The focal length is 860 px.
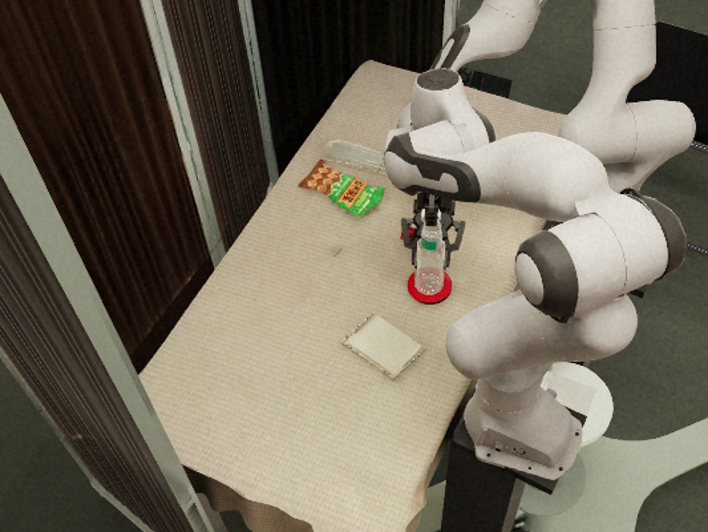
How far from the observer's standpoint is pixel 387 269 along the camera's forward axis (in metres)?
1.896

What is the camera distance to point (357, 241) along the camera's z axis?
194.7 centimetres

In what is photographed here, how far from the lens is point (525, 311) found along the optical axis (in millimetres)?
1235

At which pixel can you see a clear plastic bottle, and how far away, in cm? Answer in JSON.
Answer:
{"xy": [428, 258], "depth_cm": 173.1}

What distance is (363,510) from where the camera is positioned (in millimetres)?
1571

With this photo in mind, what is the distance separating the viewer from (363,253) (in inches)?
75.82

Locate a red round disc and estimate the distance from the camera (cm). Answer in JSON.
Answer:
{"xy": [411, 286], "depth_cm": 185.2}

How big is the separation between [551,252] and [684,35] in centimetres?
204.3

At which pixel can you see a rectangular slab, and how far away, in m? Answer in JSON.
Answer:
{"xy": [395, 346], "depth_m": 1.774}

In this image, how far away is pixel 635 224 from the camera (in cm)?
104.3

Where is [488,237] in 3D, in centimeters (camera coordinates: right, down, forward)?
(30.4, -6.5, 193.8)

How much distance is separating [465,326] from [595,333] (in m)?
0.277

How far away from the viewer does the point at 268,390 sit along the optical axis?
172.7 cm

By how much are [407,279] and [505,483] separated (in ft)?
1.567

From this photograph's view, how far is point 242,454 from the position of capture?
1.647 m

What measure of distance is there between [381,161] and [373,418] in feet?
2.190

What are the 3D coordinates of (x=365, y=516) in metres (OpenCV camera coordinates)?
(0.022, 0.457, 1.563)

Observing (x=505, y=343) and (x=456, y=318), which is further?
(x=456, y=318)

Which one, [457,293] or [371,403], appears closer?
[371,403]

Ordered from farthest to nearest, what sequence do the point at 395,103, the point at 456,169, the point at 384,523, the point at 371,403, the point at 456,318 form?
the point at 395,103
the point at 456,318
the point at 371,403
the point at 384,523
the point at 456,169
